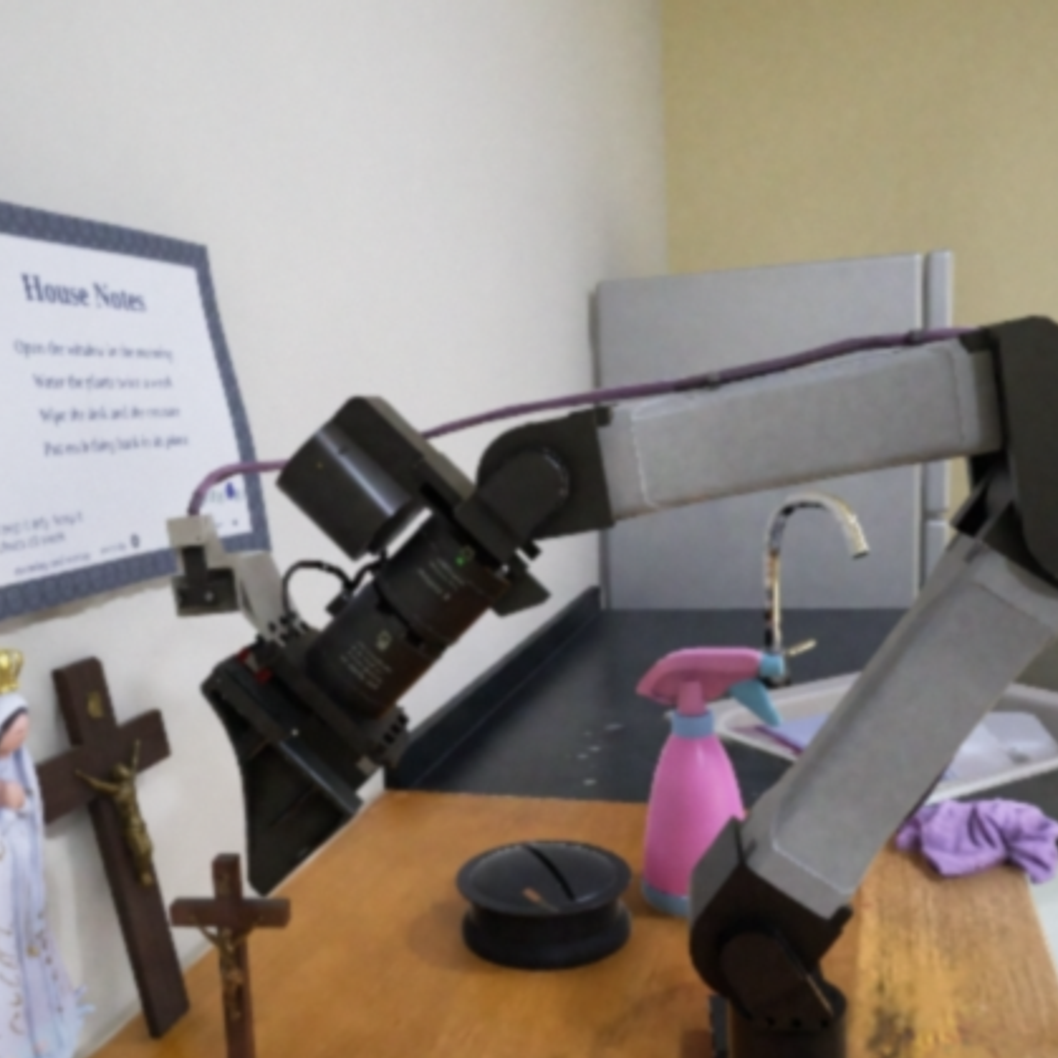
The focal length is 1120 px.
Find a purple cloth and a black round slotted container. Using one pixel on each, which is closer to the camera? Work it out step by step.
Purple cloth: at (943, 839), depth ≈ 94.9 cm
Black round slotted container: at (516, 948), depth ≈ 82.0 cm
Compare the depths: 82.0 < 94.9
Closer to the camera: black round slotted container
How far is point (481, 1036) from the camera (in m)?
0.74
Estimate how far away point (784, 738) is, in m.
1.35
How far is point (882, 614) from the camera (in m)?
2.00
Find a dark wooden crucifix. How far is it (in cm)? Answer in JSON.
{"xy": [112, 751], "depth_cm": 75.2}
